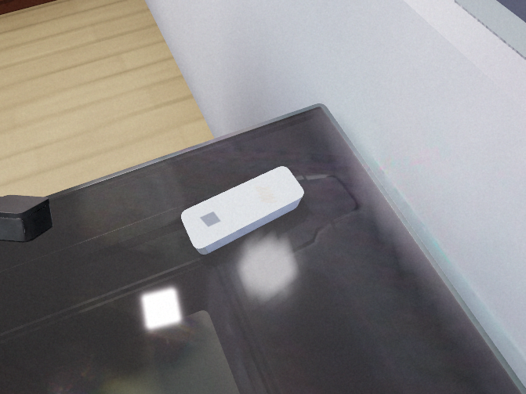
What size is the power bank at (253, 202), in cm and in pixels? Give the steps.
Real size ≈ 16.8 cm
Endpoints: (189, 235), (297, 181)
Apparent size = sqrt((297 - 189)^2 + (235 - 181)^2) = 121 px
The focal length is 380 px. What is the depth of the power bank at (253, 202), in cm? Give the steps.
Distance = focal length * real size / apparent size = 380 * 16.8 / 121 = 52.8 cm
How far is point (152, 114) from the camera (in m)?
1.81
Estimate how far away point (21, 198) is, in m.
0.35
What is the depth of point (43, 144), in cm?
174.7
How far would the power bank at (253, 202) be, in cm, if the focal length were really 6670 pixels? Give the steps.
Distance = focal length * real size / apparent size = 6670 * 16.8 / 121 = 926.1 cm
